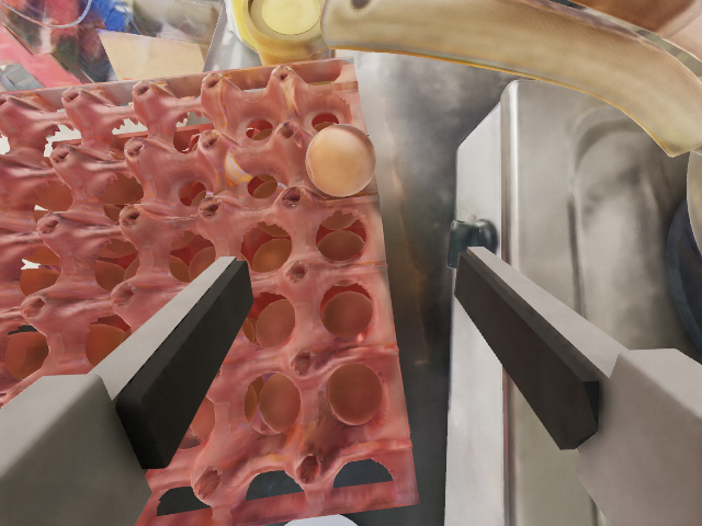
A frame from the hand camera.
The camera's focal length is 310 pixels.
the brown egg located at (336,166) camera range (m): 0.174
the red egg tray located at (376,346) observed depth (m): 0.179
direct distance the red egg tray located at (376,346)–the brown egg located at (336,166) (m): 0.105
